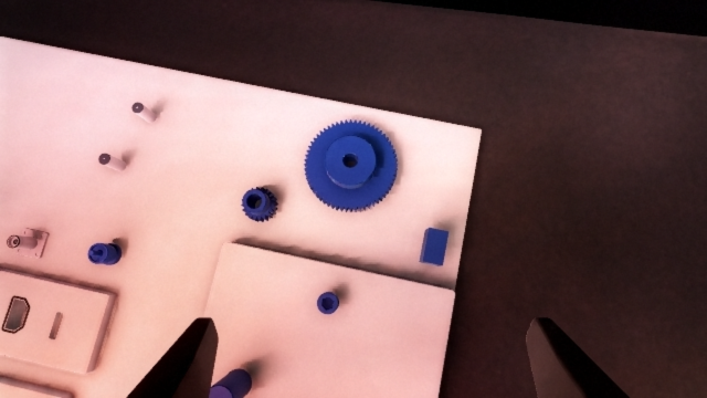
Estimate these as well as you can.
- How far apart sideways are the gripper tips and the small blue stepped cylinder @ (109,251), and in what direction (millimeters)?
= left by 161
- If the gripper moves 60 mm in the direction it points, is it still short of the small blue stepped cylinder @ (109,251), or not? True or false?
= true
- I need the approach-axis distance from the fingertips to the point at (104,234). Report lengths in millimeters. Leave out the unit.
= 139
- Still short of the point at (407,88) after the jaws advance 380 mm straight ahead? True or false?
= false
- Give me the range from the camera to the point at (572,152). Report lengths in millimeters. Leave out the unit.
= 293
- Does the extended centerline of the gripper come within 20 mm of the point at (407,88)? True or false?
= false
